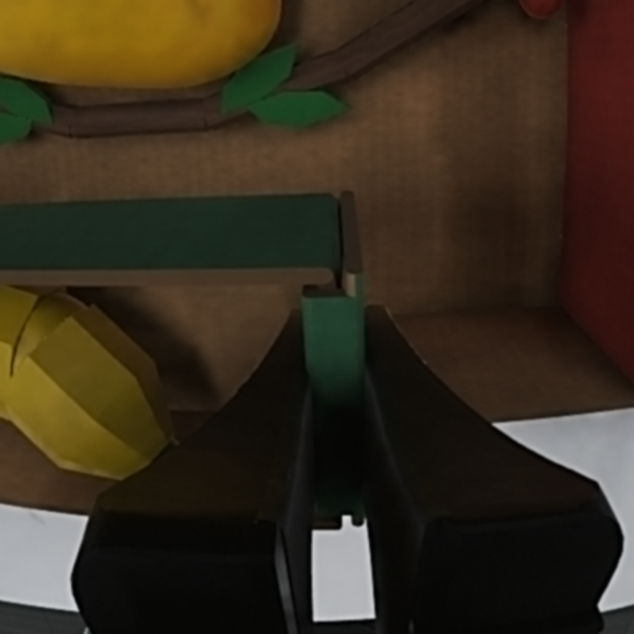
1. Give me the depth of the twig at pixel (242, 95). Give it in millimetres.
184mm
2. distance camera the point at (444, 215)
Give it in millimetres.
214mm
3. For this image, is the camera closer to the point at (511, 583) or not, when compared with the point at (386, 548)? (Y/N)
Y
4. Measure how far the point at (386, 548) and the twig at pixel (242, 95) are from each other. Give it in millimetres.
149mm
5. Can you tell how far the point at (515, 7) is from the camera in millimetres?
185mm
